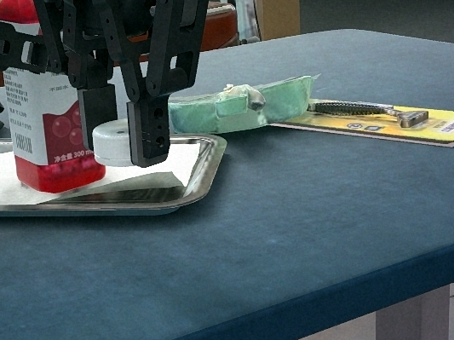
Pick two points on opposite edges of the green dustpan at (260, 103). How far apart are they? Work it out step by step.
Real size ≈ 13.1 cm
Edges: (170, 116), (310, 96)
Size in the image = sqrt((310 - 170)^2 + (116 - 96)^2) = 141 px
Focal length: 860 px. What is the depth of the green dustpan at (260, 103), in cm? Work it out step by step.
Distance from the camera = focal length * real size / size in the image = 860 * 13.1 / 141 = 79.9 cm
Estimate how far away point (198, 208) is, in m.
0.619
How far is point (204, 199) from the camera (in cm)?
63.5
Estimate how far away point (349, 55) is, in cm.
113.3
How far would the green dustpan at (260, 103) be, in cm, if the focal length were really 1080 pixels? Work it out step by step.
Distance from the camera = focal length * real size / size in the image = 1080 * 13.1 / 141 = 100.3 cm
